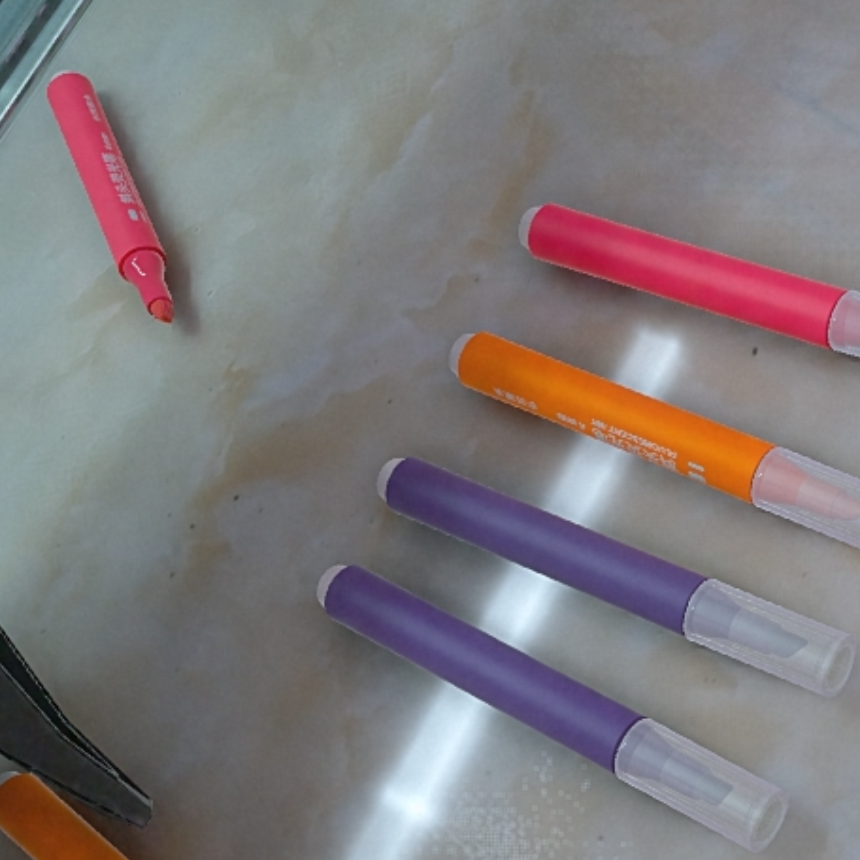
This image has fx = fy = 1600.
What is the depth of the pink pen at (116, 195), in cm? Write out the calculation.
Physical span ≈ 1.5 cm
Endpoints: (92, 206), (135, 188)
Span in the image = √((135 - 92)² + (206 - 188)²) = 47 px
Depth = focal length × physical span / span in the image = 1600 × 1.5 / 47 = 51.1 cm
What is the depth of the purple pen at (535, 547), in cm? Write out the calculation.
Physical span ≈ 1.4 cm
Endpoints: (527, 567), (550, 513)
Span in the image = √((550 - 527)² + (567 - 513)²) = 59 px
Depth = focal length × physical span / span in the image = 1600 × 1.4 / 59 = 38.0 cm
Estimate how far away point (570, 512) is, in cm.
40.7
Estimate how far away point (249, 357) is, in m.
0.473
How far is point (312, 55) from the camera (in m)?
0.520
